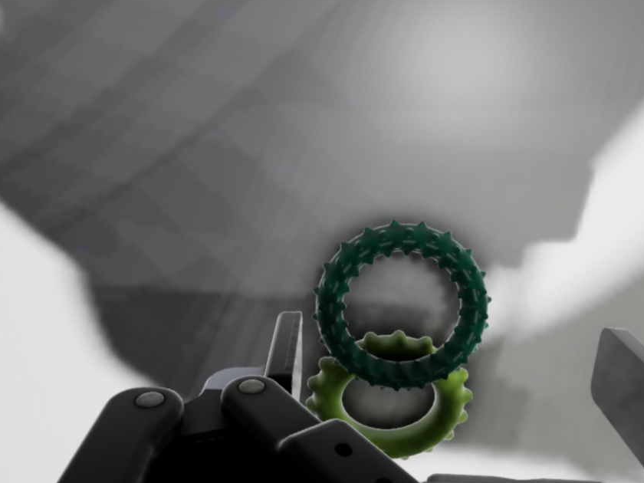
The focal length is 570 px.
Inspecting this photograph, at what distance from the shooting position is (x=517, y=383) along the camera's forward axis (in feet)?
0.757

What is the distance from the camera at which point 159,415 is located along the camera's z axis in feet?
0.335

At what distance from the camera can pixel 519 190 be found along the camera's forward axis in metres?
0.192

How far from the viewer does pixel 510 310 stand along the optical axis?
0.214 metres

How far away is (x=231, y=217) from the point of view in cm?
20.0

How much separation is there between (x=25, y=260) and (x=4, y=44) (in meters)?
0.078

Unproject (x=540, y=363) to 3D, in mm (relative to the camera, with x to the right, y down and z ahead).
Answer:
(87, 49, 226)

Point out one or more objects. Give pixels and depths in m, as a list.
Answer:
- green ring (421, 241): 0.191 m

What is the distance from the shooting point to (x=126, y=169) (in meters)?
0.193

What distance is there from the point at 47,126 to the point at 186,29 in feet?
0.191

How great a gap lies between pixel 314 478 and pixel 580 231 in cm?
15.1

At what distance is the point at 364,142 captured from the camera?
18.6cm

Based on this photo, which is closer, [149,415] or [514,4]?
[149,415]

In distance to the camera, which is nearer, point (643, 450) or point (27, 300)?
point (643, 450)

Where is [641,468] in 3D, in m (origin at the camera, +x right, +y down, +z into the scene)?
(0.141, 0.100, 0.250)

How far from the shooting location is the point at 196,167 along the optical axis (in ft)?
0.629

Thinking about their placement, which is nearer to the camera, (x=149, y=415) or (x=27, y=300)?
(x=149, y=415)

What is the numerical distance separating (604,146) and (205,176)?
13.4 cm
